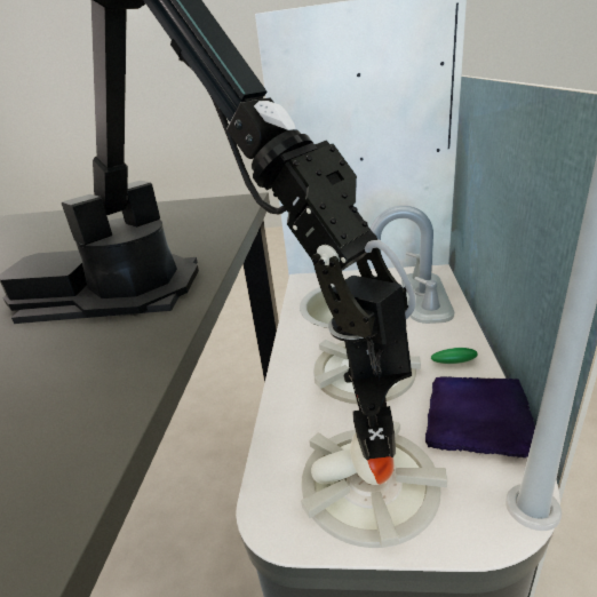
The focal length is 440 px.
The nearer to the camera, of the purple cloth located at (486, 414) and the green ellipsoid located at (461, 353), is the purple cloth.
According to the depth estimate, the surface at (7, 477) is thirty-one centimetres from the camera.
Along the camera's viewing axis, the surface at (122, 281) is fifty-two centimetres out.
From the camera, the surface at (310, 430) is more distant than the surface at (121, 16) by eleven centimetres.
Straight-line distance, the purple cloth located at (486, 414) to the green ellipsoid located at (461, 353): eleven centimetres.
